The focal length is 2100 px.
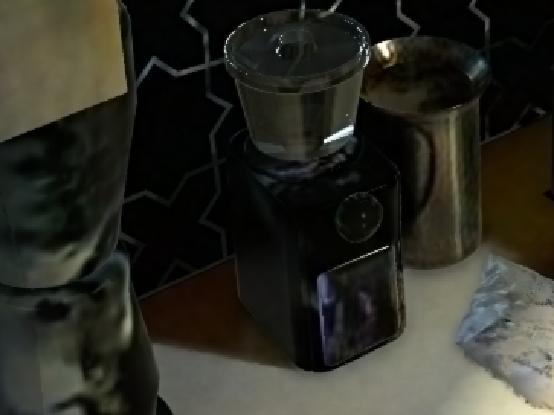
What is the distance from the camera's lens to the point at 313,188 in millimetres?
1766

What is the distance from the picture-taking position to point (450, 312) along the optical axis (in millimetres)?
1892

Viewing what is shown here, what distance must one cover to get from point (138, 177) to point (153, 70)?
103 mm

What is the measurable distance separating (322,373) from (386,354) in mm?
60

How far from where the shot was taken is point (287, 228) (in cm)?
175.9

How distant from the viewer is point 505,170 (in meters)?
2.08

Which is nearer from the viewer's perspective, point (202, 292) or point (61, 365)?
point (61, 365)

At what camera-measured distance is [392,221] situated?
179.1 cm

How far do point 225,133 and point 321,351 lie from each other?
0.23m

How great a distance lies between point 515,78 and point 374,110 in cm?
28.8

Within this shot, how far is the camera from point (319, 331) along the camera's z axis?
1.81m

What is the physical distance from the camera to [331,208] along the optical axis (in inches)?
68.80

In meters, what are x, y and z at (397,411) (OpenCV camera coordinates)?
(0.102, 0.172, 1.782)

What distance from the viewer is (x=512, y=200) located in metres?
2.03

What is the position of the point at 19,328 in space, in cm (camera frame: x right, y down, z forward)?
(-19.5, 9.2, 159.8)
